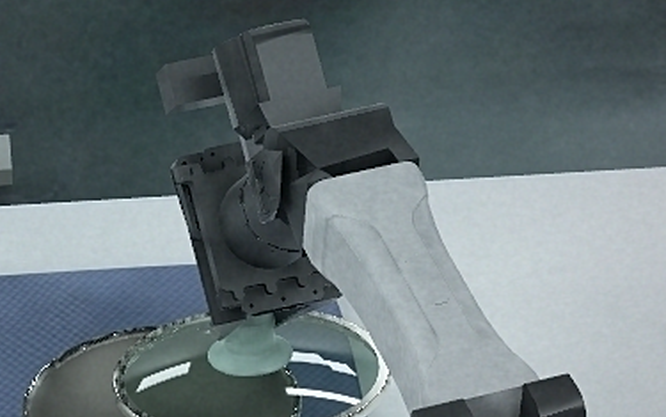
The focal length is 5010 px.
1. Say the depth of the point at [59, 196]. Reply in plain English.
Around 4.81 meters.
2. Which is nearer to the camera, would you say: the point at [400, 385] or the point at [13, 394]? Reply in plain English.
It looks like the point at [400, 385] is nearer.
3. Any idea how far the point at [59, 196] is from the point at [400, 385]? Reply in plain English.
Approximately 2.15 meters.
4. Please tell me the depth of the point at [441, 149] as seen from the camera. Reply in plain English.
4.87 meters, roughly.
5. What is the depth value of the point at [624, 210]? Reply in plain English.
The depth is 3.40 meters.
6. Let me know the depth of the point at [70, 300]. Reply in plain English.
Around 3.29 meters.
